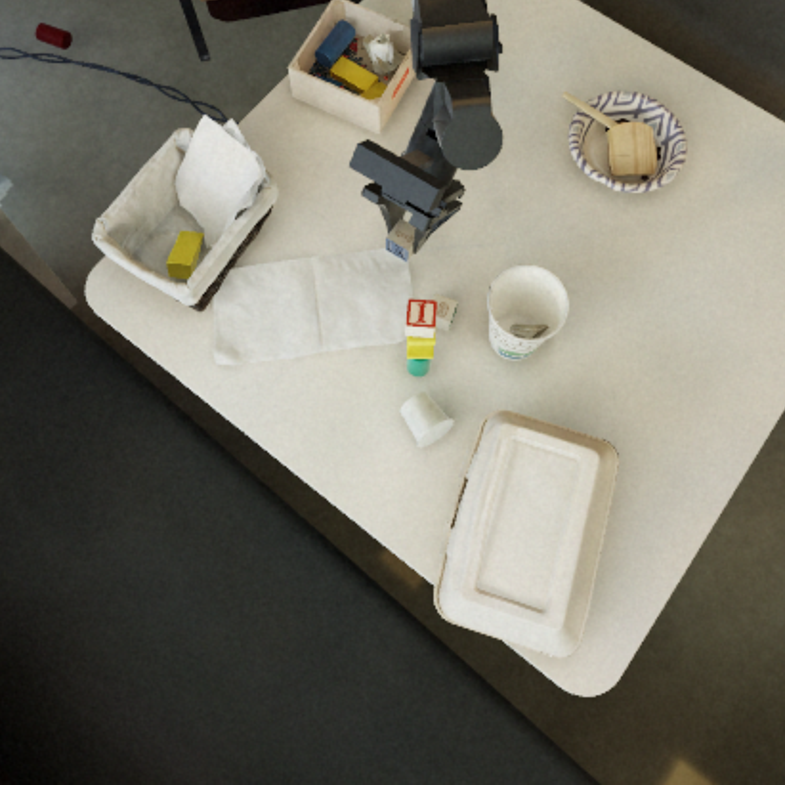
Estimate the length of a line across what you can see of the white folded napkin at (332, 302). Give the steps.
Real size ~ 24.1 cm
Opposite edges: (214, 319), (412, 292)
Size in the image = sqrt((412 - 214)**2 + (319 - 292)**2) = 200 px
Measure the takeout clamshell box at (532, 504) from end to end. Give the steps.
Real size ~ 22.5 cm
Opposite edges: (499, 639), (553, 424)
Size in the image = sqrt((553 - 499)**2 + (639 - 424)**2) = 222 px
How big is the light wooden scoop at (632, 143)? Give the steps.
Real size ~ 6.9 cm
Opposite edges: (632, 122), (632, 175)
Size in the image = 175 - 122 = 53 px
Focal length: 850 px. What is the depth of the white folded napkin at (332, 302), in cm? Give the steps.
Depth = focal length * real size / size in the image = 850 * 24.1 / 200 = 102.4 cm
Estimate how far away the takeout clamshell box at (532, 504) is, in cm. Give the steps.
Depth = focal length * real size / size in the image = 850 * 22.5 / 222 = 86.1 cm
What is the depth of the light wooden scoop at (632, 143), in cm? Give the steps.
Depth = focal length * real size / size in the image = 850 * 6.9 / 53 = 110.7 cm
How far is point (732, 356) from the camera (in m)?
1.020
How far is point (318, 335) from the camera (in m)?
1.016
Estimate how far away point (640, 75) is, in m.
1.172
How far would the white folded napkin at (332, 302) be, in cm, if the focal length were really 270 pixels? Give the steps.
Depth = focal length * real size / size in the image = 270 * 24.1 / 200 = 32.5 cm
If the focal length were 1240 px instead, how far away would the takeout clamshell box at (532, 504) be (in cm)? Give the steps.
Depth = focal length * real size / size in the image = 1240 * 22.5 / 222 = 125.7 cm
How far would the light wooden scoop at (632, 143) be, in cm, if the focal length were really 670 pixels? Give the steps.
Depth = focal length * real size / size in the image = 670 * 6.9 / 53 = 87.2 cm
